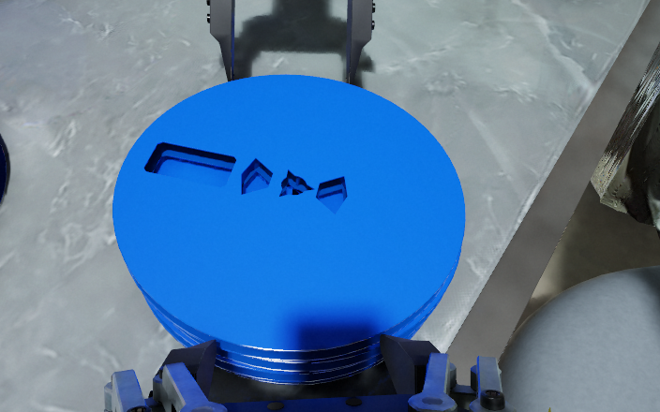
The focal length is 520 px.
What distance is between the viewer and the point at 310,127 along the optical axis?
0.960 feet

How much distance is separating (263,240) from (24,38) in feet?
0.970

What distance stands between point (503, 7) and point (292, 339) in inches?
15.86

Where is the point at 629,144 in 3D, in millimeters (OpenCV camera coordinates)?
(483, -99, 839)

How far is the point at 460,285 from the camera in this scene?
299mm

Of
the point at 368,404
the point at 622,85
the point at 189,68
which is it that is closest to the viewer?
the point at 368,404

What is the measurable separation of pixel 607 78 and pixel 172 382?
431 millimetres

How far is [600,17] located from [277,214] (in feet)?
1.341

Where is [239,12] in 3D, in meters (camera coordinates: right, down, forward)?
(-0.078, -0.166, 0.444)

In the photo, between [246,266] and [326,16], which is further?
[326,16]

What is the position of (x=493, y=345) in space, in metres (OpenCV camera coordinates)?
(0.088, 0.075, 0.278)

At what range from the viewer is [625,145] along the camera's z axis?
0.847 meters

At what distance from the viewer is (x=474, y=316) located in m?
0.287

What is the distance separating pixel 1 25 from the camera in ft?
1.333

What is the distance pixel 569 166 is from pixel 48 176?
347mm

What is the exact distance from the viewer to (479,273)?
12.01 inches

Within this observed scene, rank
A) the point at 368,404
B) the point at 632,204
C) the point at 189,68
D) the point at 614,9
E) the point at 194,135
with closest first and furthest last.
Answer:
the point at 368,404 → the point at 194,135 → the point at 189,68 → the point at 614,9 → the point at 632,204

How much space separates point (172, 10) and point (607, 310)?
0.482 meters

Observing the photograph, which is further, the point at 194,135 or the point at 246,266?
the point at 194,135

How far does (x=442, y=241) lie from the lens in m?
0.253

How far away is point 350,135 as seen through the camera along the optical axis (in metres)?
0.292

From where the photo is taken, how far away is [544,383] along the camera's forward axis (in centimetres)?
45.6

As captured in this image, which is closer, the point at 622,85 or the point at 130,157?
the point at 130,157
